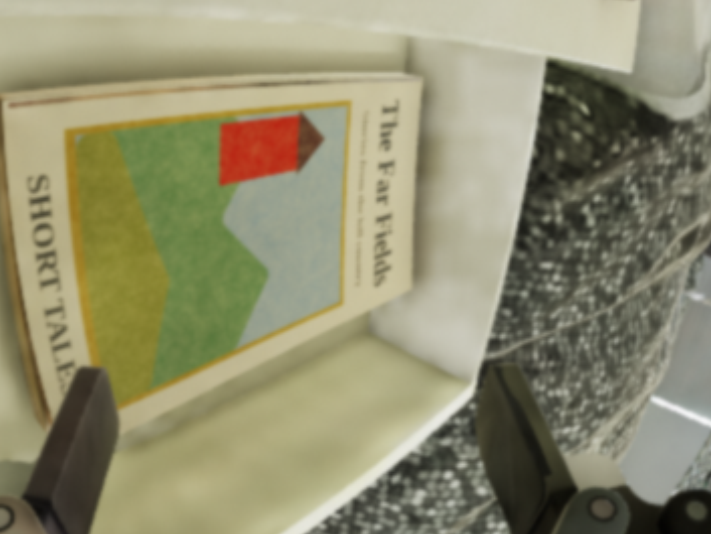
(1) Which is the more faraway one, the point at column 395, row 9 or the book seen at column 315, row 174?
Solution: The book seen at column 315, row 174, it's more distant.
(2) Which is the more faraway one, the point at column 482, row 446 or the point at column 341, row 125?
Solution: The point at column 341, row 125, it's more distant.
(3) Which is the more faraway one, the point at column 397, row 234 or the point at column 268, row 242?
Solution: The point at column 397, row 234, it's more distant.
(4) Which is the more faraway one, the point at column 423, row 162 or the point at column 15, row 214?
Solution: The point at column 423, row 162, it's more distant.
